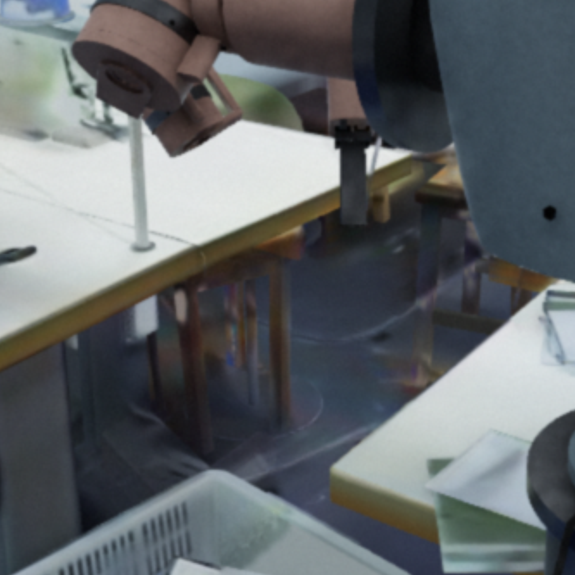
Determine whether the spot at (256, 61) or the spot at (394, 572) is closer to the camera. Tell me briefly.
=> The nearer one is the spot at (256, 61).
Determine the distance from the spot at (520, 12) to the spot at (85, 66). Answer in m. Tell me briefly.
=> Around 0.359 m.
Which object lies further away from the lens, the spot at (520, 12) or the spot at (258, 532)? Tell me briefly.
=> Looks like the spot at (258, 532).
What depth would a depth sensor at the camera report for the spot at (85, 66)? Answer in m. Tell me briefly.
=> Close to 0.849 m.
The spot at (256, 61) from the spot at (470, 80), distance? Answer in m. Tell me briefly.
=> Best guess: 0.204 m.
